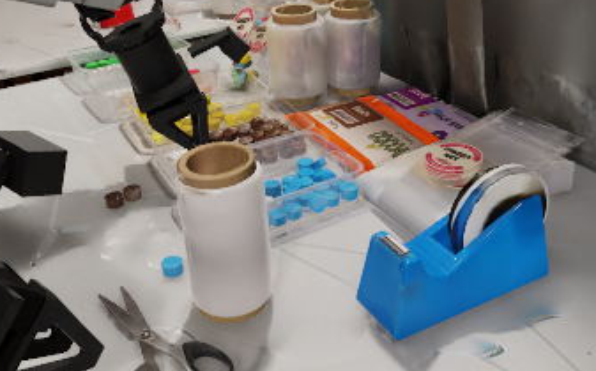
Please report the distance between the lens and the stretch film roll at pixel [358, 16]. Reply in plain English. Answer: That's 933mm.
Which of these two is further from the camera: pixel [186, 280], the black handled scissors at pixel [188, 352]? Reply in plain English. Answer: Probably pixel [186, 280].
Compute the depth of pixel [522, 80] in camera coordinates. Reply in plain English. Answer: Roughly 827mm.
Depth to pixel [23, 246], please. Reply in plain English. Answer: It's 713mm away.
Can you estimate how far the black handled scissors at pixel [188, 352] is from the stretch film roll at pixel [358, 16]? Reply in plain English. Answer: 541mm
